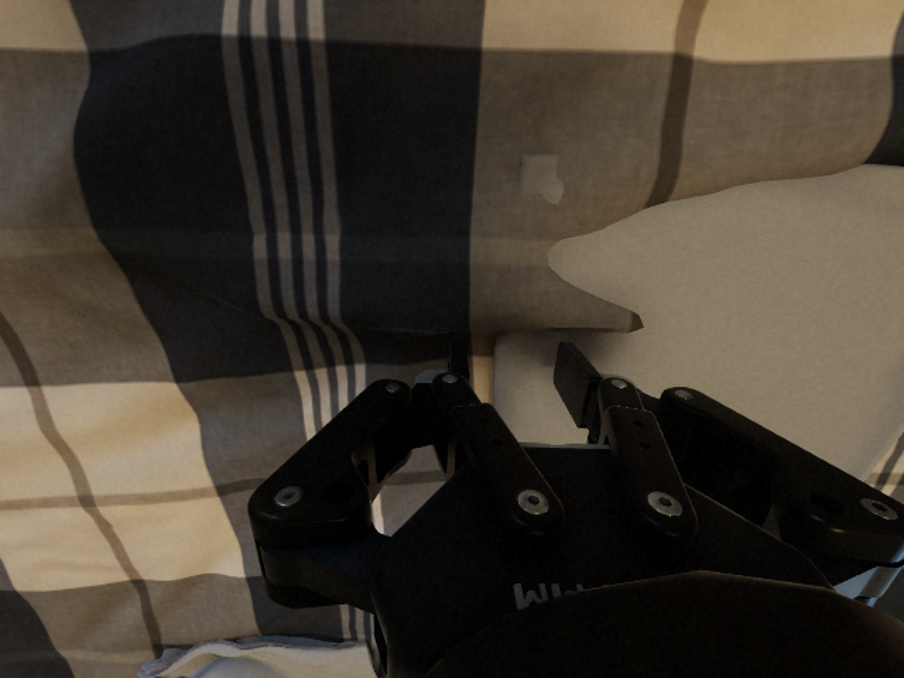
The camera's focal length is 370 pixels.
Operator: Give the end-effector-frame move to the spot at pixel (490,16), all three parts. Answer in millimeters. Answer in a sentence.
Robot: The spot at pixel (490,16) is 11 mm to the left, 132 mm up and 25 mm forward.
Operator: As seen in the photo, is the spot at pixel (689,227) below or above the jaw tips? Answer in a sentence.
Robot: In the photo, the spot at pixel (689,227) is above the jaw tips.
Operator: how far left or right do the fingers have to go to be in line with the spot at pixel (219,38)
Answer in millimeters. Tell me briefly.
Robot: Just about 114 mm to the left.
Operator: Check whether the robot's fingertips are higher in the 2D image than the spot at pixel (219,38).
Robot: No.
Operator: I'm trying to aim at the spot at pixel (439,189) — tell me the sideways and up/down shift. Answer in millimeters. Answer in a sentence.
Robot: Go 32 mm to the left and 70 mm up.
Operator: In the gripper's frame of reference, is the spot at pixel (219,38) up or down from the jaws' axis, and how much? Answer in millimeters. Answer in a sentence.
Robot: The spot at pixel (219,38) is 123 mm up.
